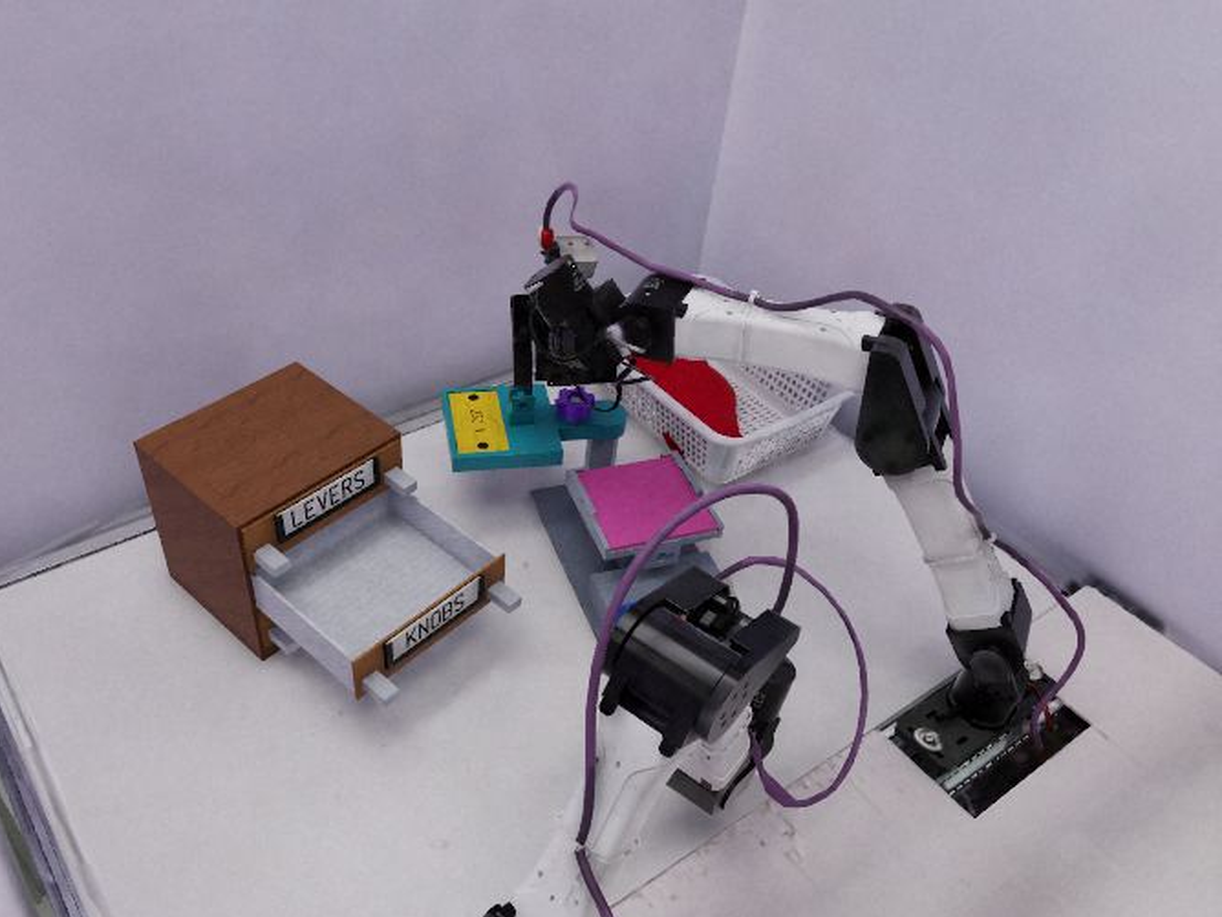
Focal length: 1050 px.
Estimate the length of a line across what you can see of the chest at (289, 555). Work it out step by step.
Physical size ~ 27.4 cm
Edge pixels: (217, 618), (402, 459)
Size in pixels = sqrt((402 - 217)**2 + (618 - 459)**2) = 244 px
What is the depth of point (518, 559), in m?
1.290
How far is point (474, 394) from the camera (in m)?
1.299
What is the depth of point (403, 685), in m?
1.143
